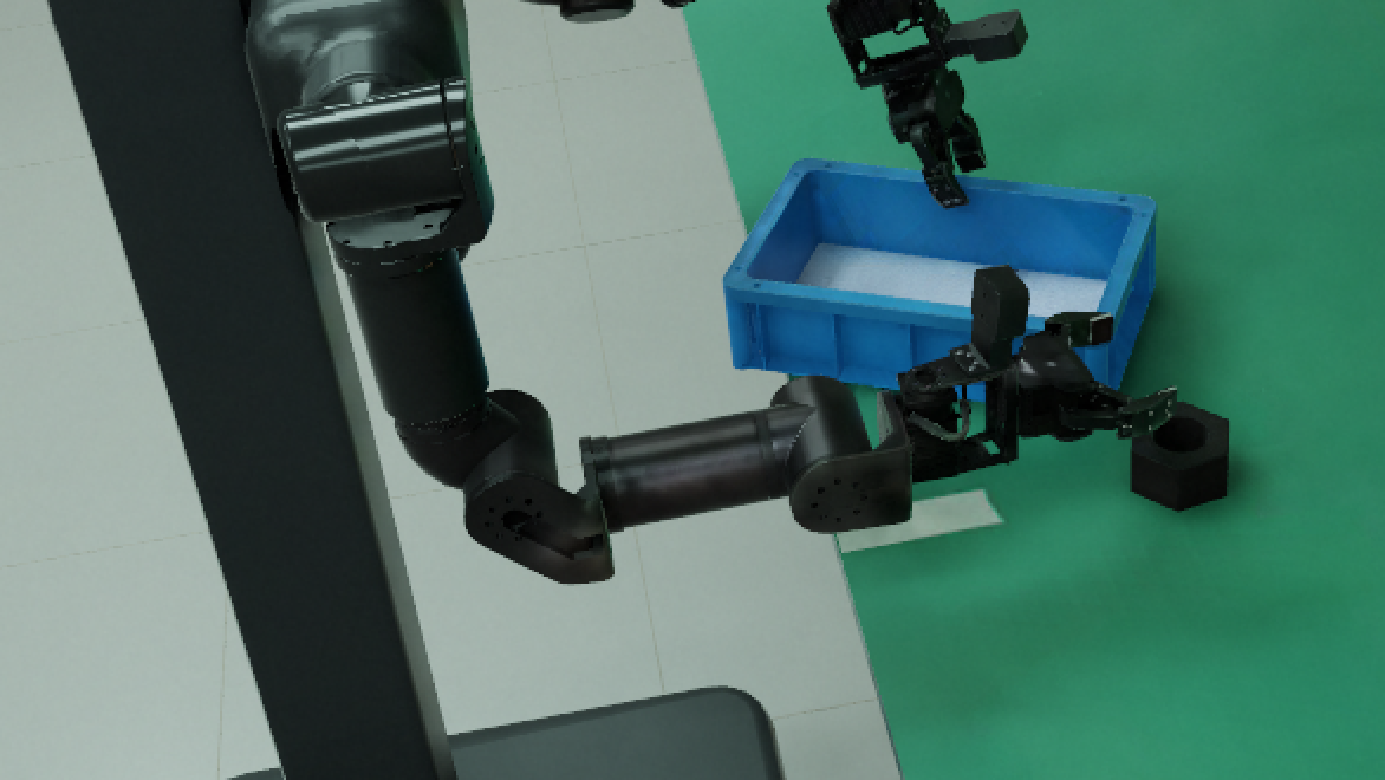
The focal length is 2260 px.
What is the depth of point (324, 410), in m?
1.943
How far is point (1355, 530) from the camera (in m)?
1.976
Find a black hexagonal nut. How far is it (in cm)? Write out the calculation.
Pixel: (1197, 447)
Edges: (1130, 457), (1229, 457)
Size in the image = 1229 - 1130 = 99 px
Physical size ≈ 8.7 cm
Depth = focal length × physical size / size in the image = 2260 × 8.7 / 99 = 198.6 cm
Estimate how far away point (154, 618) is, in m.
3.268
